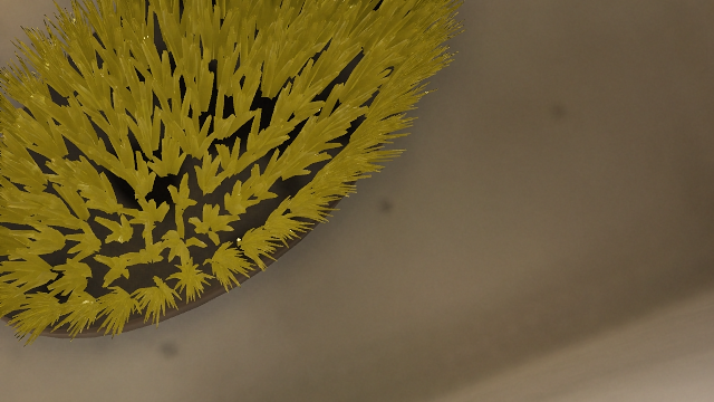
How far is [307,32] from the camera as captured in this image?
219mm

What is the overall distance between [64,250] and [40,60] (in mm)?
40

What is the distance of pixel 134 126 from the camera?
8.23 inches

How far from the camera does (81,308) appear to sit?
203 millimetres

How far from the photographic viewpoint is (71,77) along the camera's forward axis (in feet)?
0.683

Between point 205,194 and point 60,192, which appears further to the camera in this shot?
point 205,194

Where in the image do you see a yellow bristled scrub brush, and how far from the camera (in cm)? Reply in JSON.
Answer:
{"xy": [146, 132], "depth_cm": 21.1}

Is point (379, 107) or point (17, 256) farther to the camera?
point (379, 107)

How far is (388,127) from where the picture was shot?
0.218 meters

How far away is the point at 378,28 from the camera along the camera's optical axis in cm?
22.7

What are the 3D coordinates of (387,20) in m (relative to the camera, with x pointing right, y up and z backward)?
(0.006, 0.038, -0.224)

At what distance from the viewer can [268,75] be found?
0.723ft

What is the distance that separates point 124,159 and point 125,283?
28 millimetres

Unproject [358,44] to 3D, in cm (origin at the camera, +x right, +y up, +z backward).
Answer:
(0.0, 3.2, -21.7)

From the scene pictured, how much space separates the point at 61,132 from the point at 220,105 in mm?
31

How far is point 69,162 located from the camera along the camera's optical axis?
20.0 centimetres

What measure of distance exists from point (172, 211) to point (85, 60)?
3.7cm
